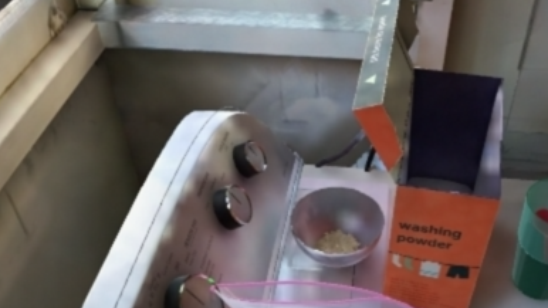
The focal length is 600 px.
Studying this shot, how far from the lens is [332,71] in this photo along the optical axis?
0.987 meters

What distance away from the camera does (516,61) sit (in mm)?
937

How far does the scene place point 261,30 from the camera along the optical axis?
0.923 meters

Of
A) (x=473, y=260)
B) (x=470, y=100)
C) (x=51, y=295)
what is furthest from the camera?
(x=51, y=295)

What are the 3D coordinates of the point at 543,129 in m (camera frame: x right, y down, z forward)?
(0.465, -0.042, 1.008)

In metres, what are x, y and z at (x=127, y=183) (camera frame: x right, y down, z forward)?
(-0.273, 0.058, 1.171)

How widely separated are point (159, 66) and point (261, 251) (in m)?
0.424

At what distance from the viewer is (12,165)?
0.767 m

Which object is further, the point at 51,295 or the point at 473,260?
the point at 51,295

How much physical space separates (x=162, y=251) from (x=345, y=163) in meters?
0.556

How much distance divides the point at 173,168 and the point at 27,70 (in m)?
0.299

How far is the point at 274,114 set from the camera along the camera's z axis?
1.062 meters

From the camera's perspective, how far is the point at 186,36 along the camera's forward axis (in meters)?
0.953

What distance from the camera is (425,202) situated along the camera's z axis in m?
0.584

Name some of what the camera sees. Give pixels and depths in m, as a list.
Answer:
- teal cup (538, 264): 0.676 m
- orange detergent box (422, 273): 0.651 m
- steel bowl (307, 212): 0.807 m

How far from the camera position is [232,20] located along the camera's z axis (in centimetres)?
93.8

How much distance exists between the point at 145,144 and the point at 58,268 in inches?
12.06

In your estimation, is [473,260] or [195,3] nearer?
[473,260]
